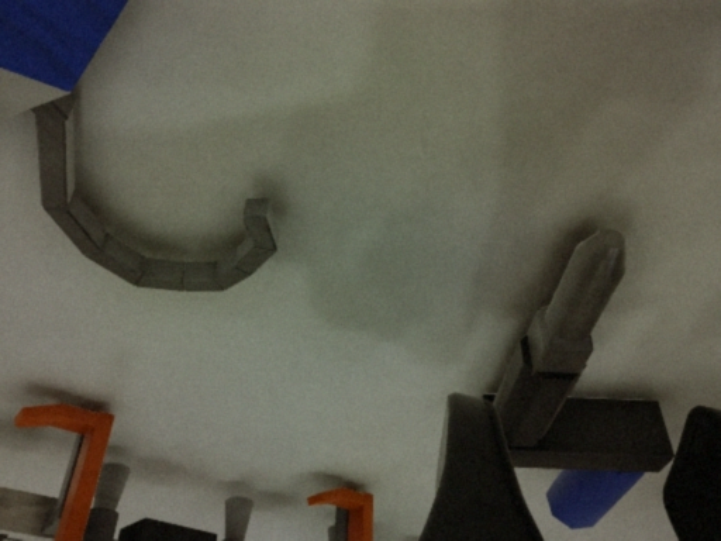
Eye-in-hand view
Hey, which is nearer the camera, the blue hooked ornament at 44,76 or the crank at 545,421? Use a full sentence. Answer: Depth-wise, of the blue hooked ornament at 44,76 and the crank at 545,421, the nearer is the blue hooked ornament.
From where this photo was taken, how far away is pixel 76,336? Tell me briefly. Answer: Pixel 76,336 appears at a camera distance of 130 millimetres.
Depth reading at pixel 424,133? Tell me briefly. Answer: In camera coordinates, pixel 424,133 has a depth of 86 millimetres.
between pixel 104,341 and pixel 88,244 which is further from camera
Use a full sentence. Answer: Between pixel 104,341 and pixel 88,244, the one lying at greater depth is pixel 104,341.
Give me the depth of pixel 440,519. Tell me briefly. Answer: Pixel 440,519 has a depth from the camera of 73 millimetres.
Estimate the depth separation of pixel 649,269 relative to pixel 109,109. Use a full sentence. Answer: The depth of pixel 649,269 exceeds that of pixel 109,109 by 25 millimetres.
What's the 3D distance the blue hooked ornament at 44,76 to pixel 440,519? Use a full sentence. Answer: In the real scene, the blue hooked ornament at 44,76 and pixel 440,519 are separated by 65 millimetres, point to point.
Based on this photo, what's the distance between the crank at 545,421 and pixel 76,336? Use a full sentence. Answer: The segment joining the crank at 545,421 and pixel 76,336 has a length of 94 millimetres.
